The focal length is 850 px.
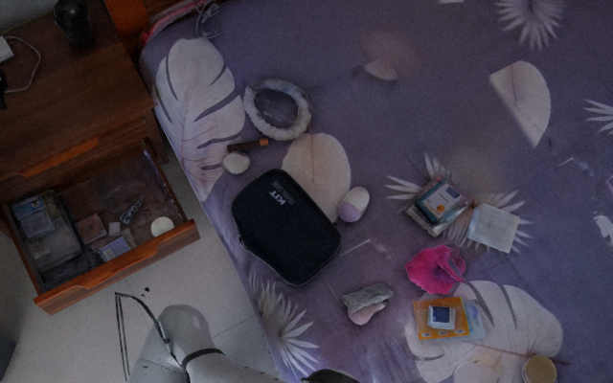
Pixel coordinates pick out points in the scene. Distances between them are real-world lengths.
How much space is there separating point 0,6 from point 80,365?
1.00 meters

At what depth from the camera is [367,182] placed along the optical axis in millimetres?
2129

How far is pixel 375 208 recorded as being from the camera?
82.95 inches

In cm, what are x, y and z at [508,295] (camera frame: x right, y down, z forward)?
(48.5, 25.0, 204.5)

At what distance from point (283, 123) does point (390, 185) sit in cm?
31.6

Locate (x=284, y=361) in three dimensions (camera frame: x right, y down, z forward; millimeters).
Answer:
(-52, 409, 2047)

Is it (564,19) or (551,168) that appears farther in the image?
(564,19)

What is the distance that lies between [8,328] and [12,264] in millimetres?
188

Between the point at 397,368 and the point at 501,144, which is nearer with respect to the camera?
the point at 397,368

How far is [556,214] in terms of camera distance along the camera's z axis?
2.11 meters

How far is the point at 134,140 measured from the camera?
234.8cm

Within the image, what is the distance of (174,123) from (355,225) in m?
0.54

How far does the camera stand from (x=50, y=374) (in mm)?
2389

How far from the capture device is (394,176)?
7.013 feet

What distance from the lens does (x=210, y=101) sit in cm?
217.5

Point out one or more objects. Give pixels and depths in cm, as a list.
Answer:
- black zip case [274, 196]: 202.8 cm

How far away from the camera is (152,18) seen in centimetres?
230.9
